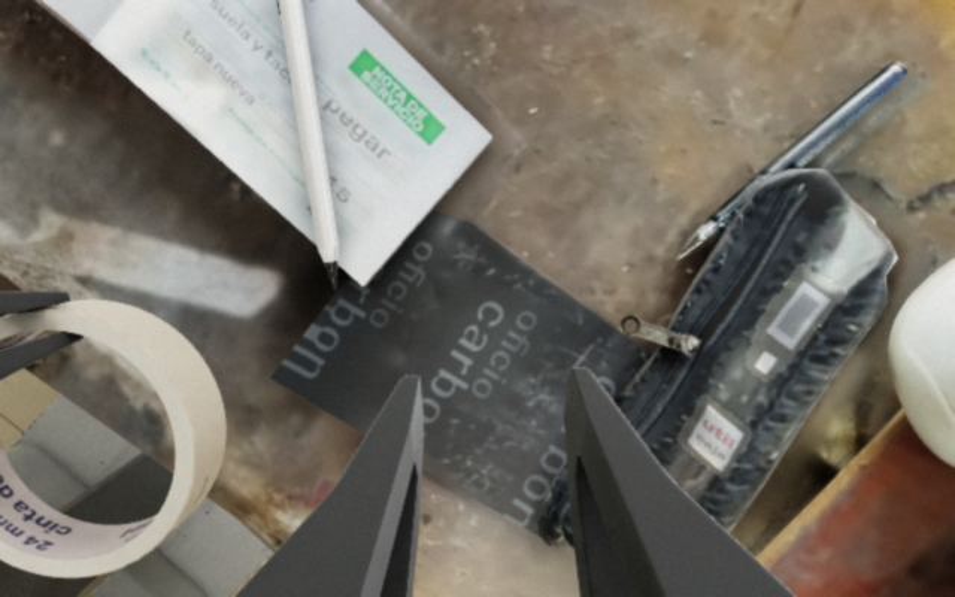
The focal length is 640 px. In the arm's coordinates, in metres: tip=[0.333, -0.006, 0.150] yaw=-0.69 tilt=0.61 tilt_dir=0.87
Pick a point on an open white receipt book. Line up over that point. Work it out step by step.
Open white receipt book: at (385, 102)
Spot straight below the gripper: (480, 291)
Gap right in the picture ≈ -0.043 m
Gap up in the picture ≈ 0.085 m
Picture right, in the arm's axes = (cos(yaw), sin(yaw)) = (cos(-0.69), sin(-0.69)) = (0.771, -0.637)
Picture up, in the arm's axes = (-sin(yaw), cos(yaw)) = (0.637, 0.771)
Move = gap right × picture right + gap up × picture up = -0.043 × (0.771, -0.637) + 0.085 × (0.637, 0.771) = (0.021, 0.093) m
Goal = tip + move = (0.333, -0.006) + (0.021, 0.093) = (0.354, 0.087) m
Length of the move = √(0.021² + 0.093²) = 0.095 m
Already lined up (within 0.02 m)? 0.095 ≥ 0.02, so no
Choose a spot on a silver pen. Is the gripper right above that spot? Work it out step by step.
Silver pen: at (819, 135)
Spot straight below the gripper: (480, 291)
Gap right in the picture ≈ 0.153 m
Gap up in the picture ≈ 0.072 m
Picture right, in the arm's axes = (cos(yaw), sin(yaw)) = (cos(-0.69), sin(-0.69)) = (0.771, -0.637)
Picture up, in the arm's axes = (-sin(yaw), cos(yaw)) = (0.637, 0.771)
Move = gap right × picture right + gap up × picture up = 0.153 × (0.771, -0.637) + 0.072 × (0.637, 0.771) = (0.164, -0.042) m
Goal = tip + move = (0.333, -0.006) + (0.164, -0.042) = (0.497, -0.048) m
Length of the move = √(0.164² + (-0.042)²) = 0.169 m
Lined up (within 0.02 m)? 0.169 ≥ 0.02, so no
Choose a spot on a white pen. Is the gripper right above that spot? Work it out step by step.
White pen: at (327, 245)
Spot straight below the gripper: (480, 291)
Gap right in the picture ≈ -0.067 m
Gap up in the picture ≈ 0.022 m
Picture right, in the arm's axes = (cos(yaw), sin(yaw)) = (cos(-0.69), sin(-0.69)) = (0.771, -0.637)
Picture up, in the arm's axes = (-sin(yaw), cos(yaw)) = (0.637, 0.771)
Move = gap right × picture right + gap up × picture up = -0.067 × (0.771, -0.637) + 0.022 × (0.637, 0.771) = (-0.038, 0.060) m
Goal = tip + move = (0.333, -0.006) + (-0.038, 0.060) = (0.295, 0.054) m
Length of the move = √((-0.038)² + 0.060²) = 0.071 m
Lined up (within 0.02 m)? 0.071 ≥ 0.02, so no
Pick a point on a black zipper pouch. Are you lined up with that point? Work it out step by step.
Black zipper pouch: at (788, 351)
Spot straight below the gripper: (480, 291)
Gap right in the picture ≈ 0.132 m
Gap up in the picture ≈ -0.023 m
Picture right, in the arm's axes = (cos(yaw), sin(yaw)) = (cos(-0.69), sin(-0.69)) = (0.771, -0.637)
Picture up, in the arm's axes = (-sin(yaw), cos(yaw)) = (0.637, 0.771)
Move = gap right × picture right + gap up × picture up = 0.132 × (0.771, -0.637) + (-0.023) × (0.637, 0.771) = (0.087, -0.102) m
Goal = tip + move = (0.333, -0.006) + (0.087, -0.102) = (0.420, -0.108) m
Length of the move = √(0.087² + (-0.102)²) = 0.134 m
Lined up (within 0.02 m)? 0.134 ≥ 0.02, so no
